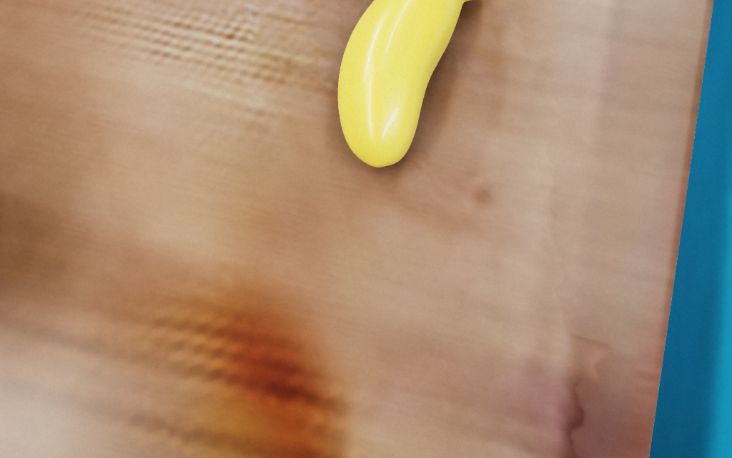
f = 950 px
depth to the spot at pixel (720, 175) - 46.0 cm
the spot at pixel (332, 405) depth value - 33.3 cm
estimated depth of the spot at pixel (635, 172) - 36.1 cm
